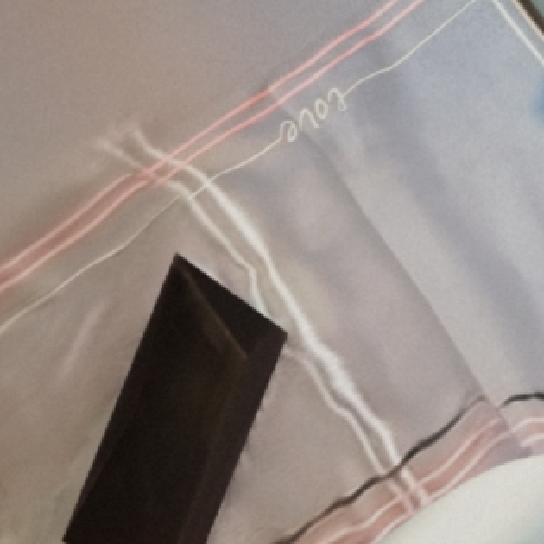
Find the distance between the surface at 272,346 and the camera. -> 98.3 centimetres.
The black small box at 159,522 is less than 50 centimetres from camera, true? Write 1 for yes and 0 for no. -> 0
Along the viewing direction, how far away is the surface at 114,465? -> 95.9 centimetres.
